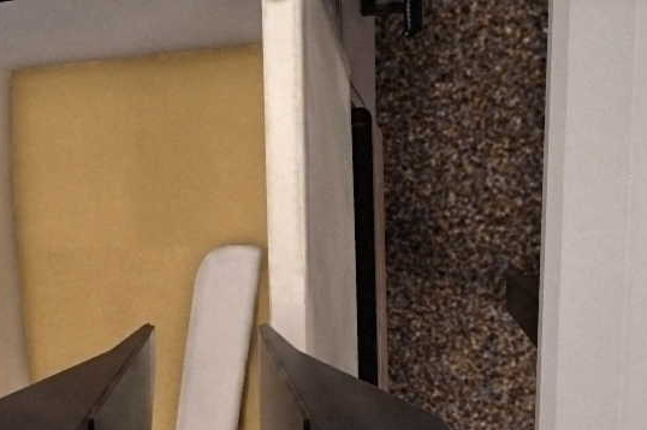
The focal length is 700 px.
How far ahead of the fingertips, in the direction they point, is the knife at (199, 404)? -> About 135 mm.
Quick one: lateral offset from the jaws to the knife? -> Left 6 mm.
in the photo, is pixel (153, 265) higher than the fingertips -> Yes.
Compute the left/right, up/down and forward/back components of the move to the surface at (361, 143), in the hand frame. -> Right 111 mm, then up 66 mm, then forward 367 mm.
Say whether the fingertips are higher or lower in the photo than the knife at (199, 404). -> Higher.
